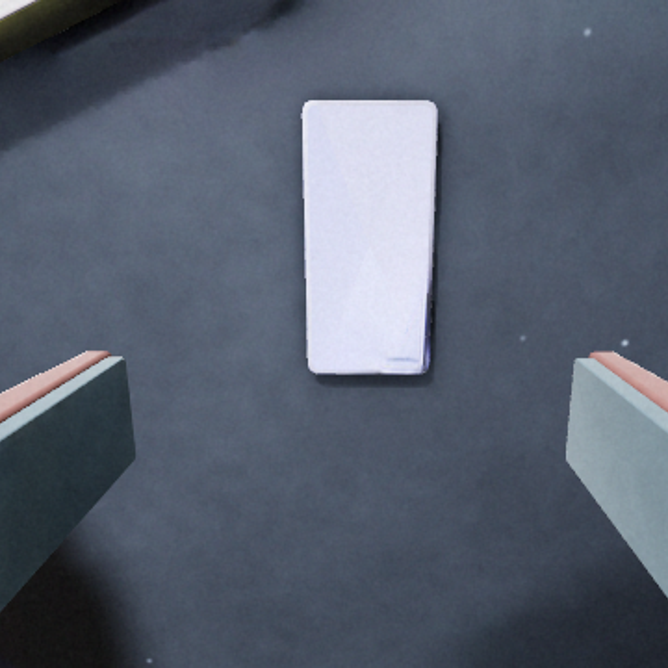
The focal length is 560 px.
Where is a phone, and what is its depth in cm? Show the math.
Position in the image: (364, 171)
Opposite edges: (370, 100), (370, 372)
Apparent span = 372 − 100 = 272 px
Physical span ≈ 15.0 cm
Depth = focal length × physical span ÷ apparent span = 560 × 15.0 ÷ 272 = 30.9 cm
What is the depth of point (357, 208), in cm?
30.9
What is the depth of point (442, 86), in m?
0.302
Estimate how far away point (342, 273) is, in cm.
31.8
